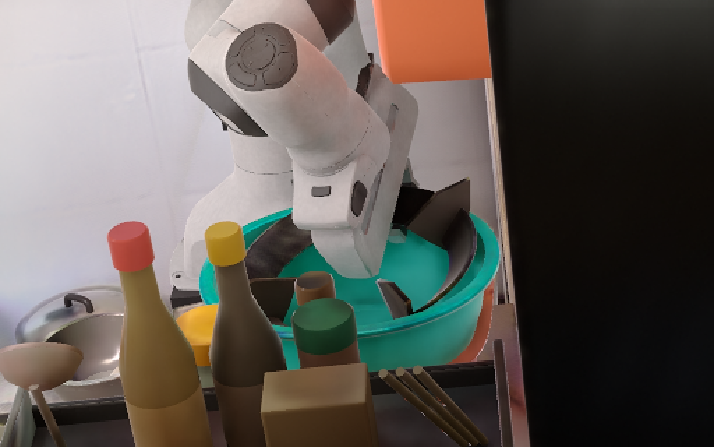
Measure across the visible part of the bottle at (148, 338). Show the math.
True span ~ 4.7 cm
Edge pixels: (119, 345), (182, 331)
Span in the image = sqrt((182 - 119)**2 + (345 - 331)**2) = 65 px
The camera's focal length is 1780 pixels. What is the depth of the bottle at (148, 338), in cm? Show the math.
Distance = focal length * true span / span in the image = 1780 * 4.7 / 65 = 128.7 cm
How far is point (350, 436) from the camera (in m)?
1.25
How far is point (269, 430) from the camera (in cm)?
125.2
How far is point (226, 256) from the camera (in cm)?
131.1
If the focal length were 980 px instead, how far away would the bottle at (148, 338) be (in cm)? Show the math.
Distance = focal length * true span / span in the image = 980 * 4.7 / 65 = 70.9 cm
